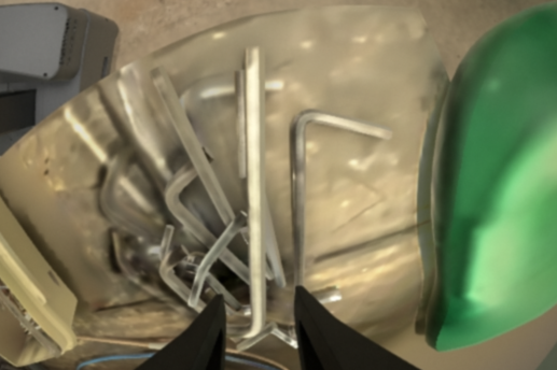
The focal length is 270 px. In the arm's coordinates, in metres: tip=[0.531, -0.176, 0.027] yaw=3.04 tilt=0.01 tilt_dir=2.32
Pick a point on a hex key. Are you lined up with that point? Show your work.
Hex key: pixel (259, 262)
Where the gripper would land: (257, 256)
Gap right in the image ≈ 0.000 m
Gap up in the image ≈ -0.004 m
Image right, in the arm's axes = (cos(yaw), sin(yaw)) = (cos(3.04), sin(3.04)) = (-0.995, 0.101)
Image up, in the arm's axes = (-sin(yaw), cos(yaw)) = (-0.101, -0.995)
Move = gap right * image right + gap up * image up = 0.000 * (-0.995, 0.101) + (-0.004) * (-0.101, -0.995) = (0.000, 0.004) m
New position = tip + move = (0.531, -0.176) + (0.000, 0.004) = (0.531, -0.172) m
Length of the move = sqrt(0.000^2 + 0.004^2) = 0.004 m
Lined up (within 0.02 m)? 0.004 < 0.02, so yes
